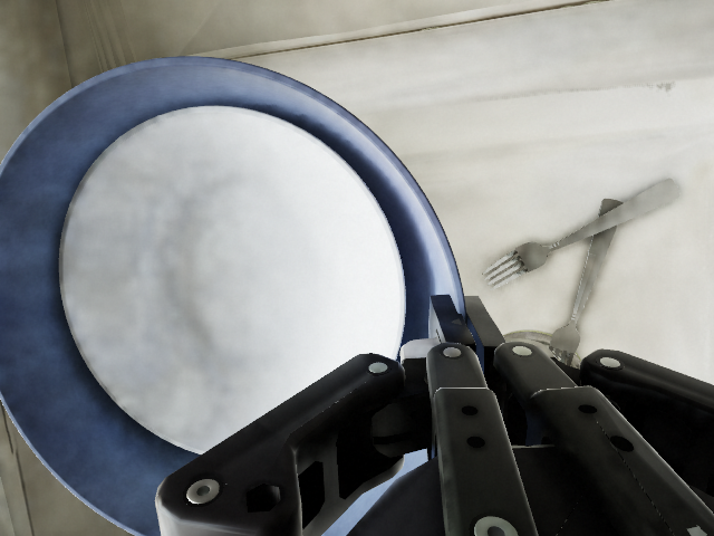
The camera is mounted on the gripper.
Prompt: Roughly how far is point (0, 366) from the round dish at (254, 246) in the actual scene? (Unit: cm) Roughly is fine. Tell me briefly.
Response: 10 cm or so.

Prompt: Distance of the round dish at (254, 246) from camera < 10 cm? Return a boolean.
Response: False

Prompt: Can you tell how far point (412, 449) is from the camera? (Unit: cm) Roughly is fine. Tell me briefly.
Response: It's about 12 cm away.

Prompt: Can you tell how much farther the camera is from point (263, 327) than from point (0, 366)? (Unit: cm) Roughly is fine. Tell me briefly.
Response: Point (263, 327) is 4 cm farther back.

